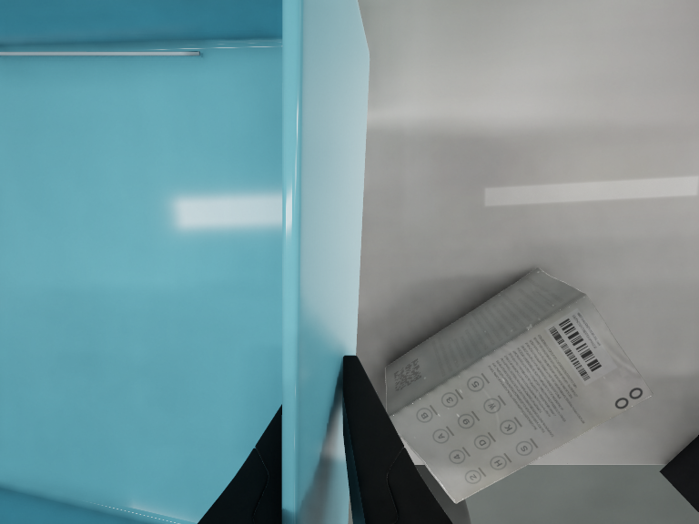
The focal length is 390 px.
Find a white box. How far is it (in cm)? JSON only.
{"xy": [491, 428], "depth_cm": 29.0}
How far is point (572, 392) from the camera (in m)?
0.28
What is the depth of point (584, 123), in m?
0.32
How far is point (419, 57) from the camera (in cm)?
31.7
